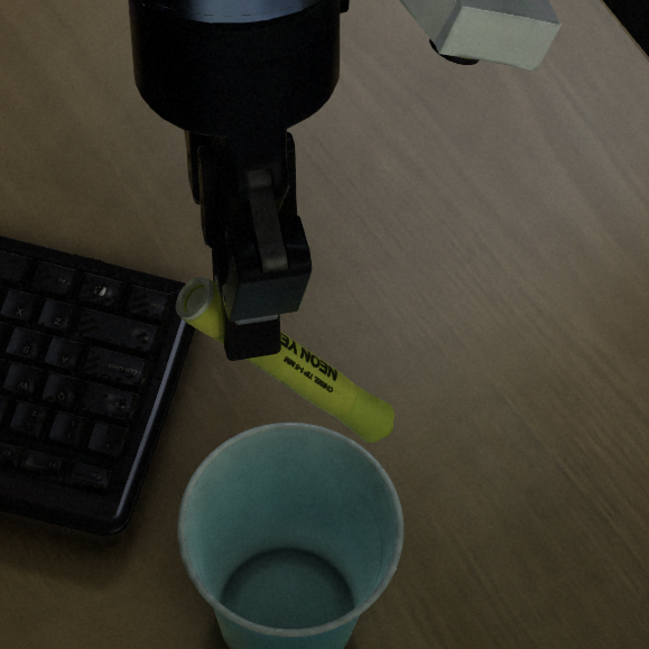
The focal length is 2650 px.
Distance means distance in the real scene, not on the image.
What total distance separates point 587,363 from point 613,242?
0.221 ft

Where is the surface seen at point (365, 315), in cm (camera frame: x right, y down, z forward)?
(2.0, -0.4, 129.5)

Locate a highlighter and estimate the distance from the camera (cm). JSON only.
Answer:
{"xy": [305, 372], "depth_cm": 105.5}

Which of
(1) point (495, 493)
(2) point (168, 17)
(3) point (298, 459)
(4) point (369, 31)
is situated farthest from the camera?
(4) point (369, 31)

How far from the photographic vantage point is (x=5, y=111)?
52.56 inches

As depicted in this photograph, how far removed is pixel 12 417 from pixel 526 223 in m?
0.28

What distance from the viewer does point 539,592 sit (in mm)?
1240

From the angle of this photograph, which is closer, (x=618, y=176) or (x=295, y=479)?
(x=295, y=479)

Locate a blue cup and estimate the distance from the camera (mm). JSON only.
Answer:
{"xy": [268, 563], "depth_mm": 1241}

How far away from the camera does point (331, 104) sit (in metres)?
1.34

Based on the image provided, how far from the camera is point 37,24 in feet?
4.45

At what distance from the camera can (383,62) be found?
135.3 centimetres

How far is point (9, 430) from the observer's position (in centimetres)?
123.7

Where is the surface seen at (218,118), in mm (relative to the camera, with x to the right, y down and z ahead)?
(-37, -72, 922)

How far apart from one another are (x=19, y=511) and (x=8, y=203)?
0.572 feet

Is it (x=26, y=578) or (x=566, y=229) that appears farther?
(x=566, y=229)

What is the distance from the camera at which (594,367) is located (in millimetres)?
1288

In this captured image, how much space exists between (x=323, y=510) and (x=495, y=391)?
0.13 m

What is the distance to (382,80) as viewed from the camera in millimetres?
1349
